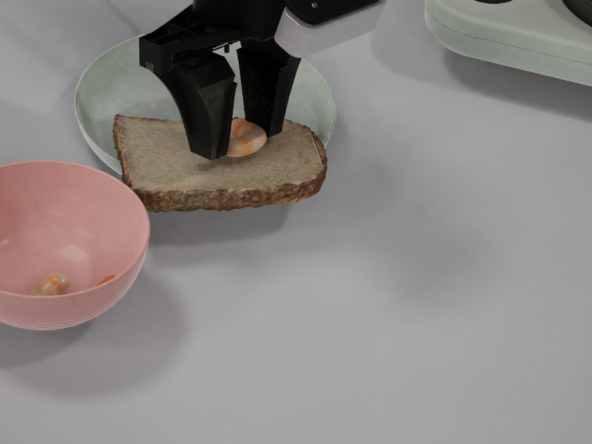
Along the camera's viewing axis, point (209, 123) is 137 cm out.
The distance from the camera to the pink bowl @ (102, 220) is 137 cm.
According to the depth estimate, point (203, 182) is 139 cm from the camera.
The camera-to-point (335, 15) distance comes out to 130 cm.
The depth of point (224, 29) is 135 cm.
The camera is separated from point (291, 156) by 142 cm.
